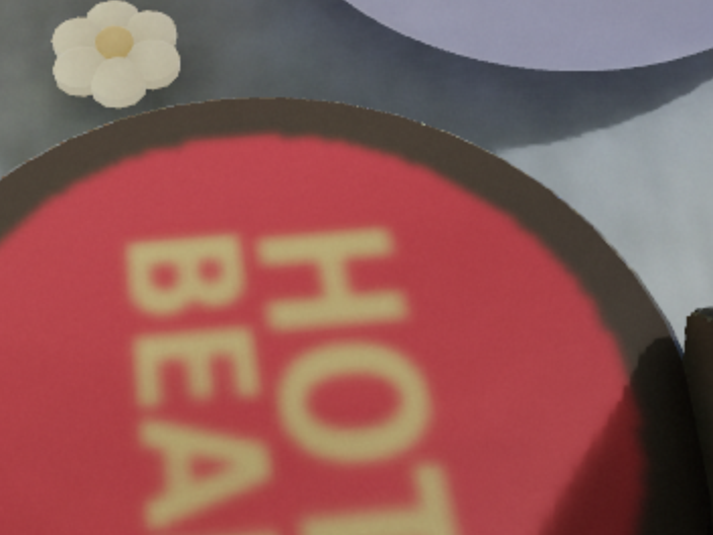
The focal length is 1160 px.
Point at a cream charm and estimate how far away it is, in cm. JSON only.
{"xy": [148, 57], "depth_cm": 17.0}
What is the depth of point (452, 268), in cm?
10.2
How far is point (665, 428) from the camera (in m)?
0.093
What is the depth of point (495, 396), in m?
0.095
